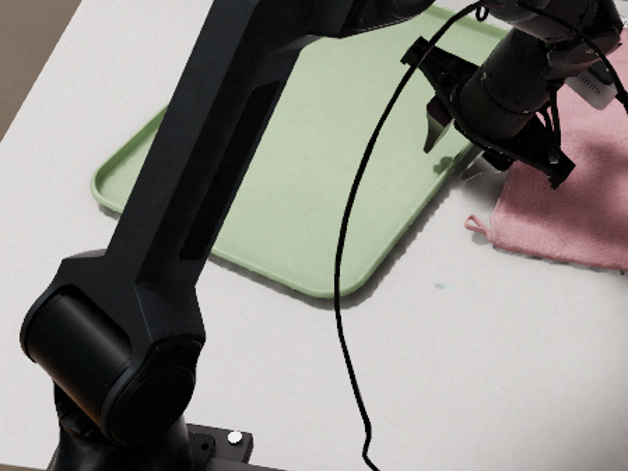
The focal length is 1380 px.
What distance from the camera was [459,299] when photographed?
3.539 feet

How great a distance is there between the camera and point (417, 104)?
123.7 cm

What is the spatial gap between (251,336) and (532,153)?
26.5 centimetres

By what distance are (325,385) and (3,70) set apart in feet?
2.579

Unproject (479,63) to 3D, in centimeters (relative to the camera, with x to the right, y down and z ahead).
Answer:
(15.4, -16.1, 127.3)

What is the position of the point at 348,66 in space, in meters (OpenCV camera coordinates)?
(0.032, -0.157, 1.279)

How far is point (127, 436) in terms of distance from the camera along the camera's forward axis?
79.7 cm

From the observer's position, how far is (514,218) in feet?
3.644

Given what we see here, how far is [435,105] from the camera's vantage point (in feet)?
3.632

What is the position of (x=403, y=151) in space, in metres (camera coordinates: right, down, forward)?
(0.078, -0.073, 1.195)

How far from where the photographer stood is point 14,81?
1658mm

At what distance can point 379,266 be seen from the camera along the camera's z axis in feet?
3.635

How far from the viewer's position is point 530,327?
105.5 centimetres

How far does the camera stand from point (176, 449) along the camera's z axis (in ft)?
2.837

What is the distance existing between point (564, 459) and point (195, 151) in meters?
0.382
